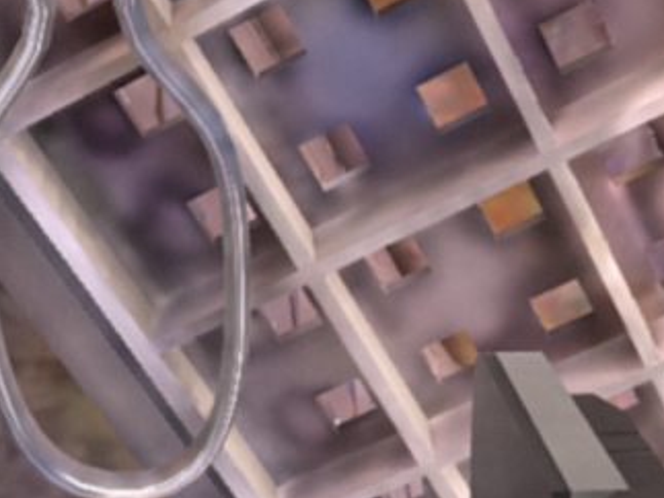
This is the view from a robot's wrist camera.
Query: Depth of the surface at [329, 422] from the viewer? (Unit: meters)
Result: 0.24
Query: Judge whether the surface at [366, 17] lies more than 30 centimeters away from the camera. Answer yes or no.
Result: no
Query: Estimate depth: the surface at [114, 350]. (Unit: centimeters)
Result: 23
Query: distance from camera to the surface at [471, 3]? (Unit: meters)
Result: 0.19
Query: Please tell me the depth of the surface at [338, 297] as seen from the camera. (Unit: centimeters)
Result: 21
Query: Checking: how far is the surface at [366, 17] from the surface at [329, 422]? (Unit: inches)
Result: 3
